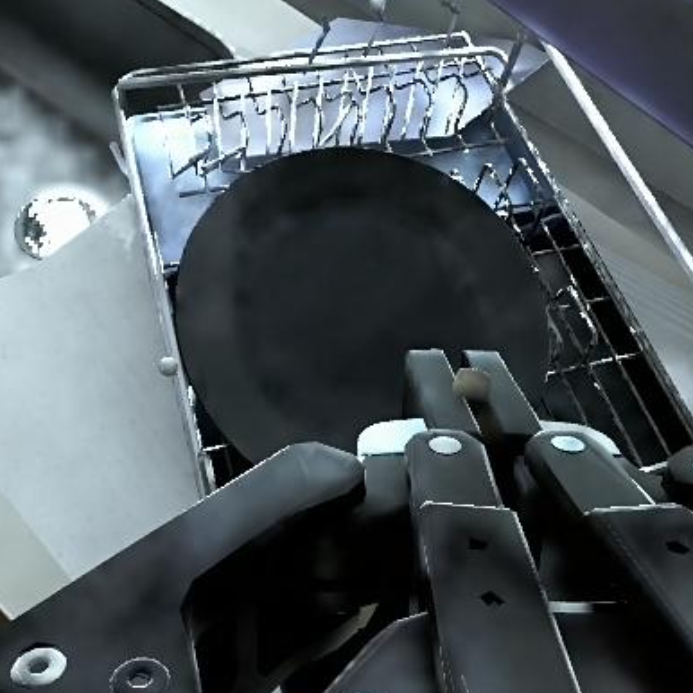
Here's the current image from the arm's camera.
Question: What's the depth of the surface at (205, 263) in this frame?
Answer: 46.5 cm

Question: From where the camera sits, does the surface at (103, 578) lie nearer than the surface at (13, 412)? Reply YES or NO.
Answer: YES

Question: At what distance from the camera does the surface at (557, 494) appear?
Answer: 11.0 cm

Question: i need the depth for the surface at (455, 225)
Answer: 51.7 cm

Question: I'd like the distance from the camera to the surface at (665, 81).
Answer: 14.3 cm

Question: What is the distance between the camera and the surface at (191, 656)?
Answer: 7.8 cm

